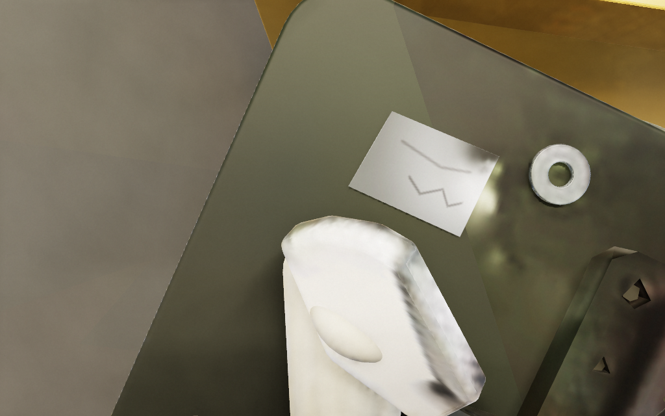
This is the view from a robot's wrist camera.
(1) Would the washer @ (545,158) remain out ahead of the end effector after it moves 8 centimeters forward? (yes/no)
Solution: no
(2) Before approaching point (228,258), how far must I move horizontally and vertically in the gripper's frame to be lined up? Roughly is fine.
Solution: To line the gripper up with point (228,258) in its own frame, it should move 3 centimeters left and 4 centimeters up.
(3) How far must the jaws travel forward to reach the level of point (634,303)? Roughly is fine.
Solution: 2 centimeters ahead.
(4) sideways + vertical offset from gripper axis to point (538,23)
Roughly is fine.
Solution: In the gripper's own frame, pointing the fingers straight at point (538,23) calls for a shift of 9 centimeters right and 10 centimeters up.
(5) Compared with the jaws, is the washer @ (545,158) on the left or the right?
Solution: Right, that's it.
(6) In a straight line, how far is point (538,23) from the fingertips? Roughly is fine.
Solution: Something like 16 centimeters.
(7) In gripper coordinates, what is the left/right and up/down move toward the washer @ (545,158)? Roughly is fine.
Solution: The gripper should go 7 centimeters right and 7 centimeters up.
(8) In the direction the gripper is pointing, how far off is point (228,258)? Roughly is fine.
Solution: 3 centimeters forward.
